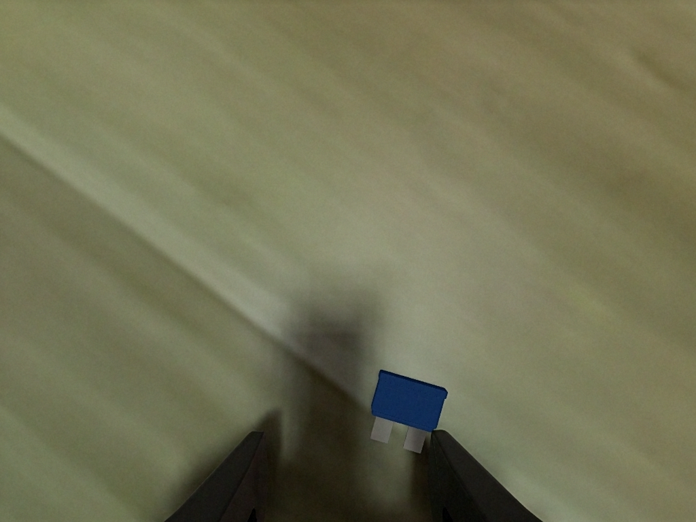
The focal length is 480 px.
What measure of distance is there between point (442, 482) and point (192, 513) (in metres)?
0.046

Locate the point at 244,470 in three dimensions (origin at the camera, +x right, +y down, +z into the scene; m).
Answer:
(-0.018, 0.036, 0.083)

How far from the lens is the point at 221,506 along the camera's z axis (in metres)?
0.071

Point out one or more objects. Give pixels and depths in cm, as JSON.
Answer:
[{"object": "blue blade fuse", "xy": [398, 395], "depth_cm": 12.7}]

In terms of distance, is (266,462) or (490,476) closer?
(490,476)

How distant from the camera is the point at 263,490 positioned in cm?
10.0

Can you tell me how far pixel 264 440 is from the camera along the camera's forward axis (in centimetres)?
10.1

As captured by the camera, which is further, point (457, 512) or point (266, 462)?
point (266, 462)

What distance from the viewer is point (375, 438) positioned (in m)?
0.128

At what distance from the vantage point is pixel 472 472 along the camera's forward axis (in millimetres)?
82

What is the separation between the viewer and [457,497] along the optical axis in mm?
81

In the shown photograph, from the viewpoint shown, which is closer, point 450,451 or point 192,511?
point 192,511

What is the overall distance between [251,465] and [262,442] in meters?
0.011

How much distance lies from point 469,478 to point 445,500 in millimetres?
12

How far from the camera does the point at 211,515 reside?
69 millimetres

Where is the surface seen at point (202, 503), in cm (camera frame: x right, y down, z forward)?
(-2.1, 3.6, 7.2)

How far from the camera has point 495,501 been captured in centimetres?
7.2
